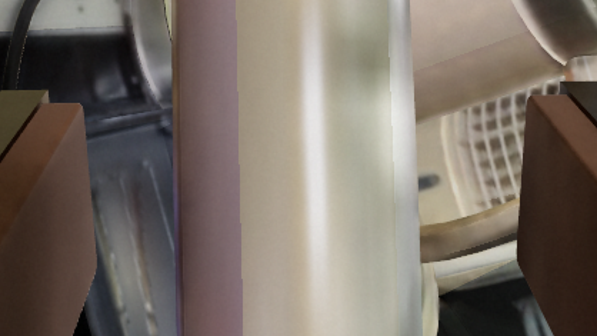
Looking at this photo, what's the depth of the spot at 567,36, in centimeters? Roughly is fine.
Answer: About 43 centimeters from the camera.
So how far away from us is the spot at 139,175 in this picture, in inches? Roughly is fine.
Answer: Around 19 inches.
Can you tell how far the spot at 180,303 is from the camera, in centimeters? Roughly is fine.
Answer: I'd estimate 8 centimeters.
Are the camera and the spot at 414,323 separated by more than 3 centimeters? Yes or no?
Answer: Yes.
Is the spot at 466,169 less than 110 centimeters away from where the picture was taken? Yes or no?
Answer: No.
